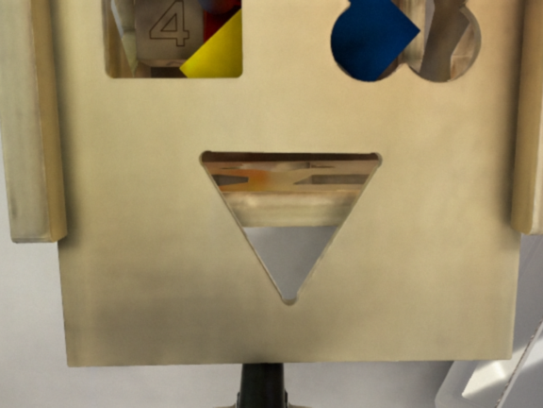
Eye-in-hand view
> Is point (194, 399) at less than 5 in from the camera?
no
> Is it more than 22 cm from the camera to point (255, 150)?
no
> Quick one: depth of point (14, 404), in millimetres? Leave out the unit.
282
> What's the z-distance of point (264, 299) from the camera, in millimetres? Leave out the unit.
140
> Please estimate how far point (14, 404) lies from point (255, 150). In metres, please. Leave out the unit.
0.241
